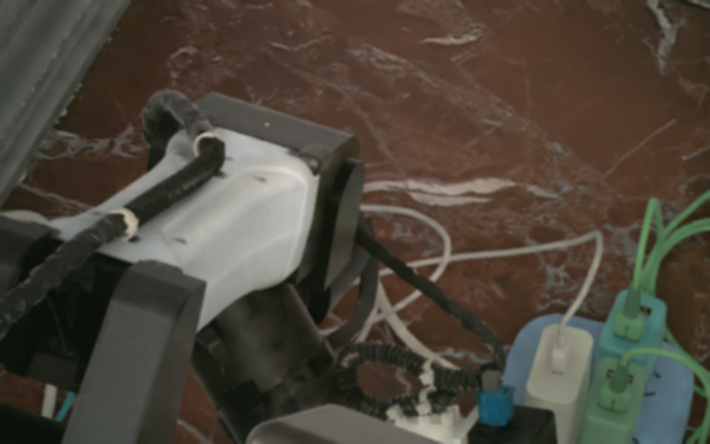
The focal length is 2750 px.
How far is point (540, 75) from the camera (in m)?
1.588
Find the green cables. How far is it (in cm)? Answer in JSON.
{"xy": [649, 280], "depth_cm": 144.3}
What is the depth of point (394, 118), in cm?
156.9
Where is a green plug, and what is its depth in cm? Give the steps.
Location: (620, 401)
Opposite edges: (586, 398), (639, 411)
Size in the image = √((639 - 586)² + (411 - 398)²) = 55 px
Real size ≈ 2.7 cm
Depth = focal length × real size / size in the image = 2750 × 2.7 / 55 = 135.0 cm
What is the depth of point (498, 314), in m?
1.488
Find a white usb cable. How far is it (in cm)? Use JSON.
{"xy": [447, 242], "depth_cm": 145.5}
